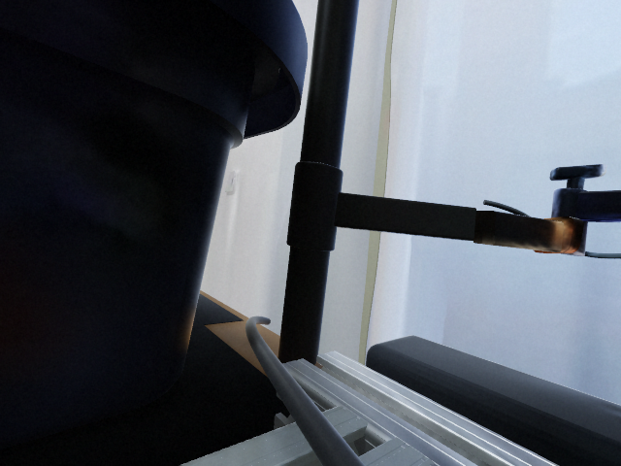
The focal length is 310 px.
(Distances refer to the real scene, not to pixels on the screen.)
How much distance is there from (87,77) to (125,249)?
0.225ft

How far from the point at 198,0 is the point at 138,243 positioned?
0.357ft

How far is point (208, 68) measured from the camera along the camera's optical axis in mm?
141

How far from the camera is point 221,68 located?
5.79 inches

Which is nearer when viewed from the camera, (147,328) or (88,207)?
(88,207)

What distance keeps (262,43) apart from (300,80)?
0.040 meters

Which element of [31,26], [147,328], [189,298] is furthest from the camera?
[189,298]

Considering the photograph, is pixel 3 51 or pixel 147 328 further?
pixel 147 328

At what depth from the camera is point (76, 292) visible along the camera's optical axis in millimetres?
124

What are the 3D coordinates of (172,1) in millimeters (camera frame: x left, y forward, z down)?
(57, 126, -95)

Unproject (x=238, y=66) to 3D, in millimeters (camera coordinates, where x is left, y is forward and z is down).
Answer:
(37, 158, -86)

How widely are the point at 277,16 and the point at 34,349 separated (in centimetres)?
17.1

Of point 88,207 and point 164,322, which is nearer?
point 88,207

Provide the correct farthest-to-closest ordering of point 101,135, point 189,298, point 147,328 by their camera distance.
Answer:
point 189,298
point 147,328
point 101,135

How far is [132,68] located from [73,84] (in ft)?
0.070

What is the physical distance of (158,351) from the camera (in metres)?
0.153

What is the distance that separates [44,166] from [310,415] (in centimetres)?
12.4

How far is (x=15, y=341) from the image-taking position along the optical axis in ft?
0.374

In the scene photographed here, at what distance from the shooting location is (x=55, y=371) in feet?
0.407

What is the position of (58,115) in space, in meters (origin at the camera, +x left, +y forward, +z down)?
(0.092, 0.112, -0.043)

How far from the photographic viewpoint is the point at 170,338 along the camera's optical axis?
0.158m

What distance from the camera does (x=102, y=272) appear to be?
12.9 cm

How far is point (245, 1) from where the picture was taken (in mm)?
124
